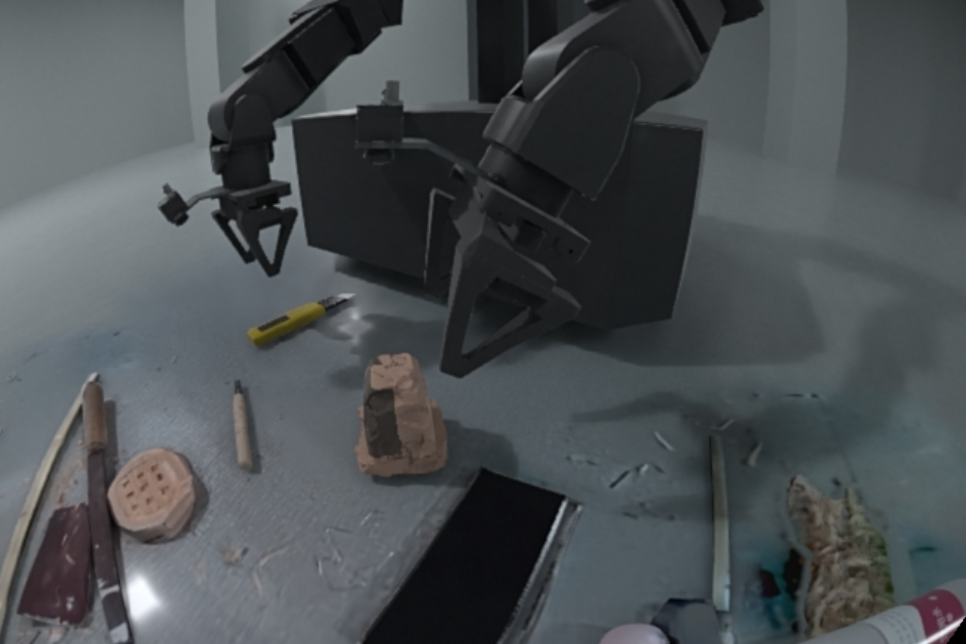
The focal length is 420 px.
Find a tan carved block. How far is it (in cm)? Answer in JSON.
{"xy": [416, 439], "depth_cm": 29.4}
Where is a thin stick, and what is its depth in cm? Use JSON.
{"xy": [718, 601], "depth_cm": 17.8}
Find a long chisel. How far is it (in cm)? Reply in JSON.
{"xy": [112, 579], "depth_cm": 17.8}
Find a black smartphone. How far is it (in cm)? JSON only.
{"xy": [484, 564], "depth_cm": 22.7}
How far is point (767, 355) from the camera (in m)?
0.417
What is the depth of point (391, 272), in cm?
65.9
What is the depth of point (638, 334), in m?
0.478
